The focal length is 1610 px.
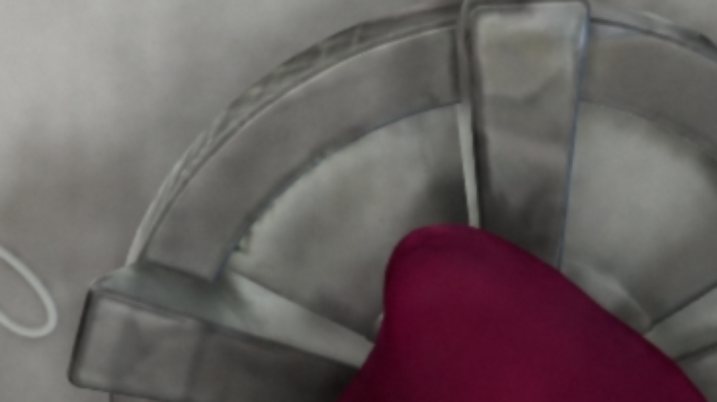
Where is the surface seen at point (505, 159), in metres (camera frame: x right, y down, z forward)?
(0.021, -0.006, 0.235)

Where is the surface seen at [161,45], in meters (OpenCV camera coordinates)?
(-0.031, -0.024, 0.252)

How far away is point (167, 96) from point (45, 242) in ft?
0.106

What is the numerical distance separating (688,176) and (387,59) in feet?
0.177

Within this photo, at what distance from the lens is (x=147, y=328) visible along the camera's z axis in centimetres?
24.1

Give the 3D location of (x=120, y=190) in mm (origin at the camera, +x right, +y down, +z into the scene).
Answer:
(-39, -2, 260)

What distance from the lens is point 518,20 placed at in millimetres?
228

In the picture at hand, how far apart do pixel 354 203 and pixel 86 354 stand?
49mm

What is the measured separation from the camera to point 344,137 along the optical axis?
24.7 cm

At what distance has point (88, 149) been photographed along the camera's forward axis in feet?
0.843

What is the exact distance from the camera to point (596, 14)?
9.65 inches

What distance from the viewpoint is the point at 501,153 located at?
235 mm

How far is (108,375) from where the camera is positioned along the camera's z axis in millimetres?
244

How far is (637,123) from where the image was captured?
258 mm

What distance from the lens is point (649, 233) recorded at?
0.847 ft
